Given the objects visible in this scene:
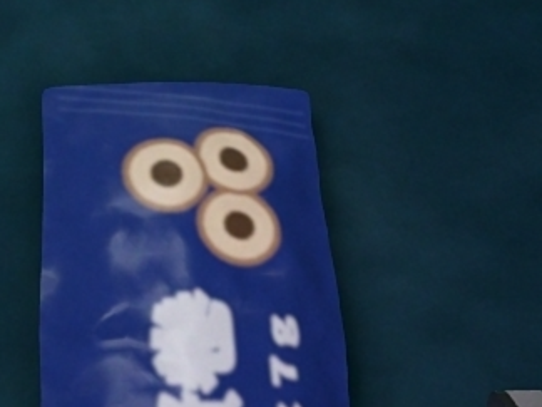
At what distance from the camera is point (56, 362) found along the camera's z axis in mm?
200

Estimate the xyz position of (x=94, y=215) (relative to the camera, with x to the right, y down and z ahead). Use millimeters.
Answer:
(-38, 2, 215)

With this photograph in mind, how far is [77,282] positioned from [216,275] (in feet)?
0.096

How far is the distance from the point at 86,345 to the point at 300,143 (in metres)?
0.071

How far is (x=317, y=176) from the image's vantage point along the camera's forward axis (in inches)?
9.11

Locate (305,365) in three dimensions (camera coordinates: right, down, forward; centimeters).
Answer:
(0.7, 3.2, 20.1)

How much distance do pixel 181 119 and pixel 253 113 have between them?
1.9 centimetres

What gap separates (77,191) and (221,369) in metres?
0.054

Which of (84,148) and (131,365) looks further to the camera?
(84,148)

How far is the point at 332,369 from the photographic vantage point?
206mm

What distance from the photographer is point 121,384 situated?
7.59 inches

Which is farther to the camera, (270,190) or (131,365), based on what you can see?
(270,190)

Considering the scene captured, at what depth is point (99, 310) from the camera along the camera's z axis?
201 mm

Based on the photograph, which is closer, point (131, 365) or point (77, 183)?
point (131, 365)

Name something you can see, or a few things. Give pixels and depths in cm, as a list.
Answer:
- blue cookie packet (208, 389): 19.1 cm

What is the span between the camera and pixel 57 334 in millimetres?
204

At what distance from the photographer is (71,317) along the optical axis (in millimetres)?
204

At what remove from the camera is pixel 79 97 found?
0.795 ft
